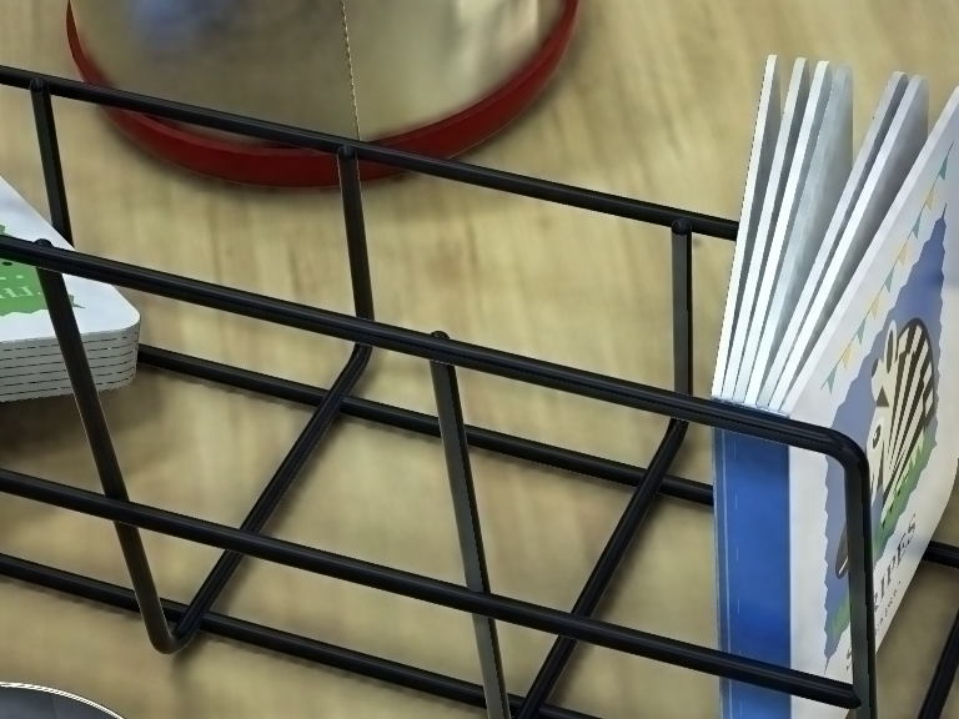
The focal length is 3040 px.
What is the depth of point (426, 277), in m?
0.629
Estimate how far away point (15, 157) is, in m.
0.667
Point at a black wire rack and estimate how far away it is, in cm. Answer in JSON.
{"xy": [176, 288], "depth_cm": 46.6}
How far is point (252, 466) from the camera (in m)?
0.593
